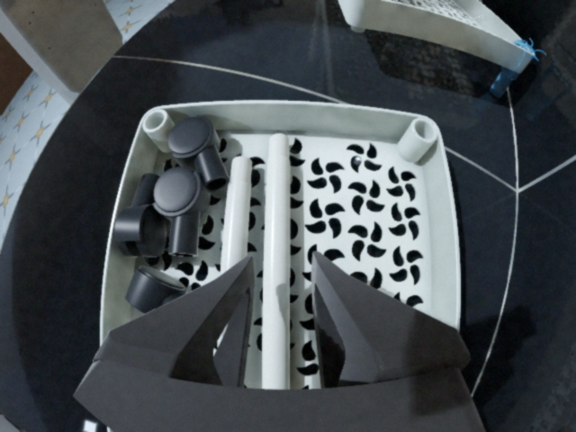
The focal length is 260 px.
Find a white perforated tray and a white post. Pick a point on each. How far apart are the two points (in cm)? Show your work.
White perforated tray: pixel (472, 40), depth ≈ 14.4 cm
White post: pixel (272, 372), depth ≈ 11.6 cm
Difference in the image plane ≈ 28.7 cm
Depth difference = 14.4 − 11.6 = 2.8 cm
Total distance = √(difference in the image plane² + depth difference²) = √(28.7² + 2.8²) = 28.8 cm
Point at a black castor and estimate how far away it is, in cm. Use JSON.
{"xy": [138, 238], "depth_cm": 12.1}
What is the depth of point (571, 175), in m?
0.100
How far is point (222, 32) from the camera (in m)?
0.223
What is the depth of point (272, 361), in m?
0.118
